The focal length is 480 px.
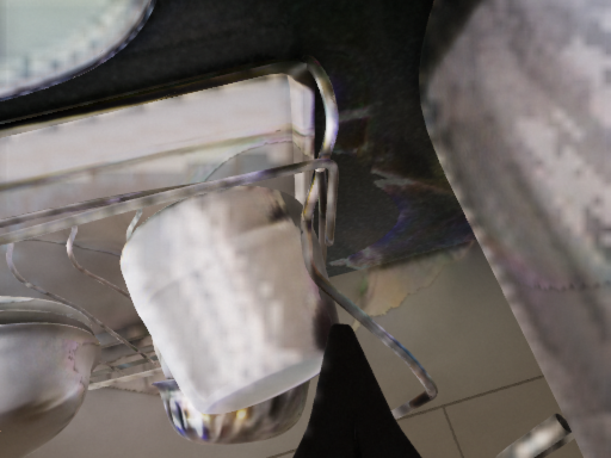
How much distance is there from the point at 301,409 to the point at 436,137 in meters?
0.227

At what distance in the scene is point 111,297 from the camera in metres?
0.432

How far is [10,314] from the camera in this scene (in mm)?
279

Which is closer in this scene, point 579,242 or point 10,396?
point 579,242

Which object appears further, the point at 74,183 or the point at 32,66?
the point at 74,183

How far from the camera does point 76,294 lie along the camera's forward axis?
0.409 m

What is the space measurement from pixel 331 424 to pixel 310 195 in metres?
0.183

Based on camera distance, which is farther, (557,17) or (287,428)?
(287,428)

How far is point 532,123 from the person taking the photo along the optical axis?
0.173 m

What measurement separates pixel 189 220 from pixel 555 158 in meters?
0.166

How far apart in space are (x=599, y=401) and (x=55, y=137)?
0.274 metres

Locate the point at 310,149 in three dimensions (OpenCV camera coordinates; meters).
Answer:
(0.003, -0.050, 0.301)

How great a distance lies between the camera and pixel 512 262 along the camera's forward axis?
206 mm

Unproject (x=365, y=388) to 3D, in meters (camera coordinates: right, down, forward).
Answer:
(0.012, 0.031, 0.093)

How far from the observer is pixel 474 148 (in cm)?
21.1

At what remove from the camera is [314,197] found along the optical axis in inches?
10.26

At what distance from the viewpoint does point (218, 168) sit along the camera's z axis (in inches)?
12.36
